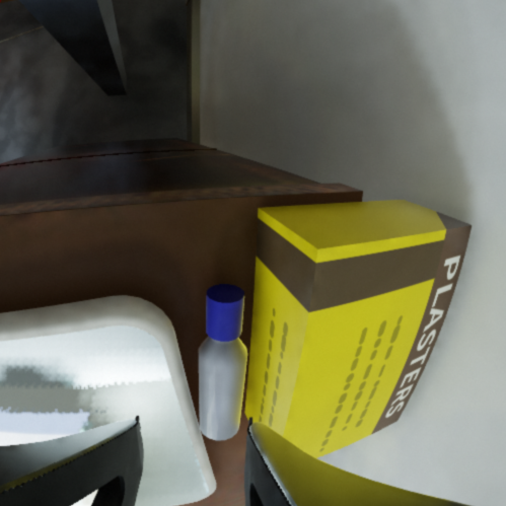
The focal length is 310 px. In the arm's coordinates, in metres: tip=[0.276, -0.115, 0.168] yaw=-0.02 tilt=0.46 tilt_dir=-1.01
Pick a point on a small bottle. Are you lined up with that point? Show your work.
Small bottle: pixel (229, 364)
Going straight down, the gripper lands at: (160, 292)
Error right in the image ≈ 0.029 m
Error up in the image ≈ -0.031 m
Image right, in the arm's axes = (cos(yaw), sin(yaw)) = (cos(-0.02), sin(-0.02)) = (1.000, -0.020)
Image up, in the arm's axes = (-sin(yaw), cos(yaw)) = (0.020, 1.000)
Move = error right × image right + error up × image up = 0.029 × (1.000, -0.020) + (-0.031) × (0.020, 1.000) = (0.028, -0.032) m
New position = tip + move = (0.276, -0.115) + (0.028, -0.032) = (0.304, -0.147) m
Distance to move = √(0.028² + (-0.032)²) = 0.043 m
Lined up (within 0.02 m)? 0.043 ≥ 0.02, so no
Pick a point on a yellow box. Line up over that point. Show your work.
Yellow box: pixel (392, 275)
Going straight down, the gripper lands at: (160, 292)
Error right in the image ≈ 0.090 m
Error up in the image ≈ 0.022 m
Image right, in the arm's axes = (cos(yaw), sin(yaw)) = (cos(-0.02), sin(-0.02)) = (1.000, -0.020)
Image up, in the arm's axes = (-sin(yaw), cos(yaw)) = (0.020, 1.000)
Move = error right × image right + error up × image up = 0.090 × (1.000, -0.020) + 0.022 × (0.020, 1.000) = (0.090, 0.020) m
New position = tip + move = (0.276, -0.115) + (0.090, 0.020) = (0.366, -0.095) m
Distance to move = √(0.090² + 0.020²) = 0.092 m
Lined up before the move (within 0.02 m)? 0.092 ≥ 0.02, so no
